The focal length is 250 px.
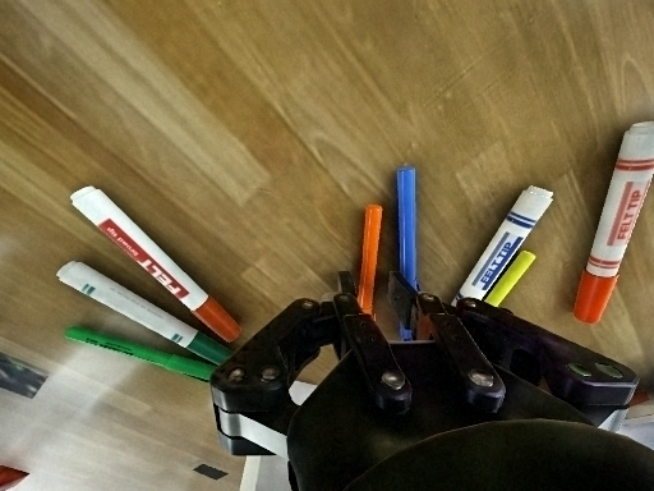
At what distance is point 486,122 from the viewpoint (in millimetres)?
132

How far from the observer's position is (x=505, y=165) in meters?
0.143

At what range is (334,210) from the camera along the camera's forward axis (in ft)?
0.505

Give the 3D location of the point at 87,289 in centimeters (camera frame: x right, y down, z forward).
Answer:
(-15.5, 2.9, 16.0)

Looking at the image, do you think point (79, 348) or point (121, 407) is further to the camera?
point (121, 407)

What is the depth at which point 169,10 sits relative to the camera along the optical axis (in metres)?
0.109

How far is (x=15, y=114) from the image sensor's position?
12.6 centimetres

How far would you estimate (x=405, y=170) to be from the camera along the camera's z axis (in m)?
0.134

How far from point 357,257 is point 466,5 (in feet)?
0.447

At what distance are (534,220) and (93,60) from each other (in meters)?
0.243

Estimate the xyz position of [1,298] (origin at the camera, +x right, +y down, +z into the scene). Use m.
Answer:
(-0.237, 0.039, 0.181)

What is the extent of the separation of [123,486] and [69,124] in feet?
1.484

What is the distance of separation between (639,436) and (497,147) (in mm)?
224

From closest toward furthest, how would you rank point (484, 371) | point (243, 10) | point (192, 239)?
1. point (484, 371)
2. point (243, 10)
3. point (192, 239)

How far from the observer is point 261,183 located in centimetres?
14.5

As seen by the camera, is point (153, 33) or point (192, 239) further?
point (192, 239)

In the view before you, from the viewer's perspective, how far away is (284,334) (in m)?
0.096
